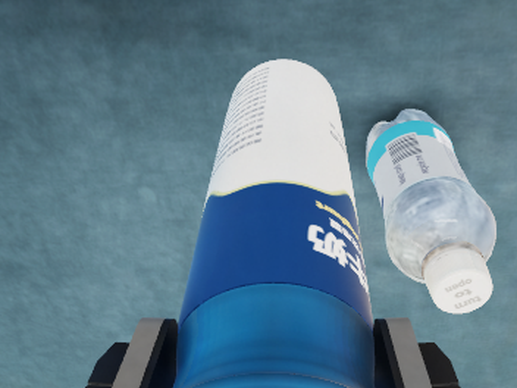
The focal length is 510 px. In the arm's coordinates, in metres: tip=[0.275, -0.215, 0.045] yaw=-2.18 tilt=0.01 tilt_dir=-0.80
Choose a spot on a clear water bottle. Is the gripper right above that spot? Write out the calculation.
Clear water bottle: at (420, 184)
Spot straight below the gripper: (276, 346)
Error right in the image ≈ 0.076 m
Error up in the image ≈ -0.056 m, ignoring height (the point only appears above the landing spot because of the viewpoint)
Image right, in the arm's axes = (cos(yaw), sin(yaw)) = (cos(-2.18), sin(-2.18)) = (-0.572, -0.820)
Image up, in the arm's axes = (-sin(yaw), cos(yaw)) = (0.820, -0.572)
Move = error right * image right + error up * image up = 0.076 * (-0.572, -0.820) + (-0.056) * (0.820, -0.572) = (-0.089, -0.030) m
New position = tip + move = (0.275, -0.215) + (-0.089, -0.030) = (0.186, -0.245) m
Distance to move = sqrt((-0.089)^2 + (-0.030)^2) = 0.094 m
Lined up (within 0.02 m)? 0.094 >= 0.02, so no
